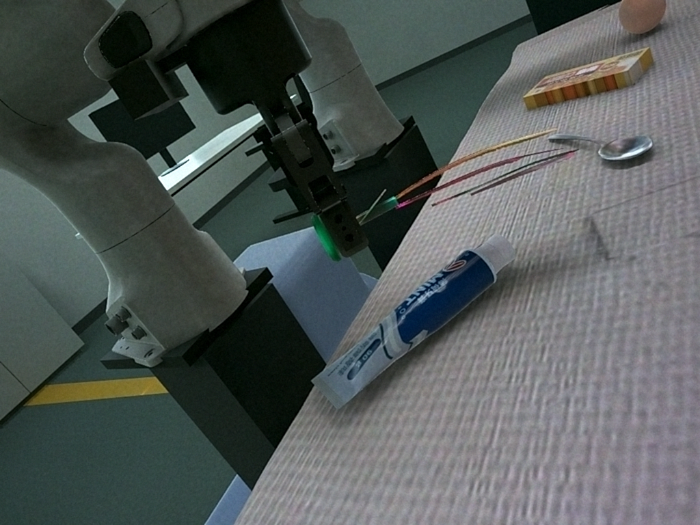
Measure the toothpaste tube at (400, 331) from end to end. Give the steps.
Actual span ~ 19.0 cm
Edges: (324, 394), (509, 242)
Span in pixels = sqrt((509 - 324)**2 + (394 - 242)**2) = 239 px
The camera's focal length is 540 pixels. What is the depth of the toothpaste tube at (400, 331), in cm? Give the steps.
Distance = focal length * actual span / span in pixels = 540 * 19.0 / 239 = 42.9 cm
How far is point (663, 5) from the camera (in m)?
0.775
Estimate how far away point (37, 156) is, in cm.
57.4
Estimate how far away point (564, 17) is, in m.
1.911
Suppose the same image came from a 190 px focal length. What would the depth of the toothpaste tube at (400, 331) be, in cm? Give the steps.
Distance = focal length * actual span / span in pixels = 190 * 19.0 / 239 = 15.1 cm
